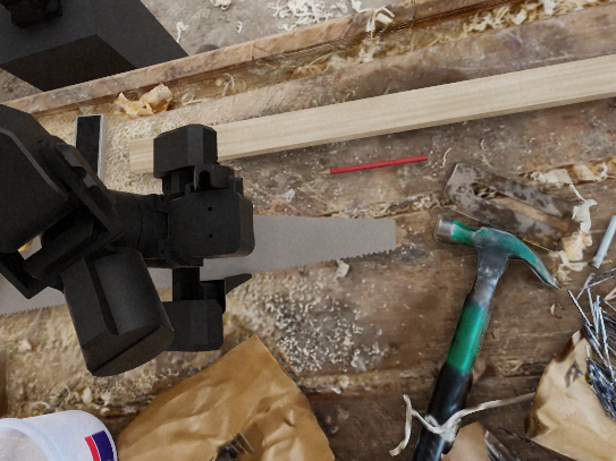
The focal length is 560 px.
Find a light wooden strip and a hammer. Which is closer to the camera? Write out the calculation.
Light wooden strip: pixel (252, 141), depth ≈ 57.0 cm
Hammer: pixel (487, 275), depth ≈ 48.8 cm
Comparison: 48.8 < 57.0
Closer: hammer
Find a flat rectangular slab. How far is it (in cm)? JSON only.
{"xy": [522, 203], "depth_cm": 50.2}
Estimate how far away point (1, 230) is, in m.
0.330
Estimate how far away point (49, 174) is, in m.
0.326
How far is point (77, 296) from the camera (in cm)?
34.0
